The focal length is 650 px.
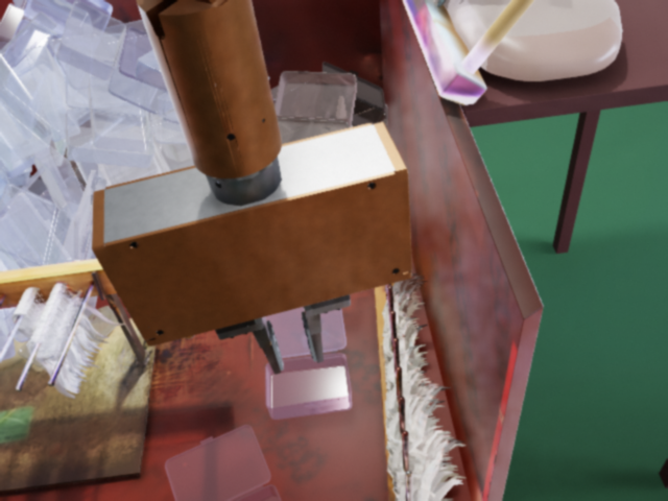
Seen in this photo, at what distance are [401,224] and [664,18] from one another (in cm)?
37.2

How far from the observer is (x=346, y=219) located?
33.1 centimetres

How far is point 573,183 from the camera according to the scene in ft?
5.69

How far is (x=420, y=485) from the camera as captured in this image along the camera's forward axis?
507mm

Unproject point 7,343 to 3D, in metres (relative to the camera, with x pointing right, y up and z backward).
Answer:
(-0.276, -0.079, -0.552)

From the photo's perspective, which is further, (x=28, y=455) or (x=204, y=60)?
(x=28, y=455)

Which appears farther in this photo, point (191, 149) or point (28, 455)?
point (28, 455)

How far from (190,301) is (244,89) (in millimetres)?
129

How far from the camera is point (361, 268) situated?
14.22 inches

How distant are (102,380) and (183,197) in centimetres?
45.7

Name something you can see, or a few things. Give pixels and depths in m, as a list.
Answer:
- rack (459, 80): 0.478 m
- loose empty clear box (85, 142): 0.691 m

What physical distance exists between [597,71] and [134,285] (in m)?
0.37

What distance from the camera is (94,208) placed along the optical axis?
32.6 centimetres

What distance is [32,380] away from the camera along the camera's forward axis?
2.357 feet

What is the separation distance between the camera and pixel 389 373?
579 millimetres

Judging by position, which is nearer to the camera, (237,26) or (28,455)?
(237,26)

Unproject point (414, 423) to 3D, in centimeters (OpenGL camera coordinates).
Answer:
(6.7, -14.3, -54.1)

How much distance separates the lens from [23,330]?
1.936 ft
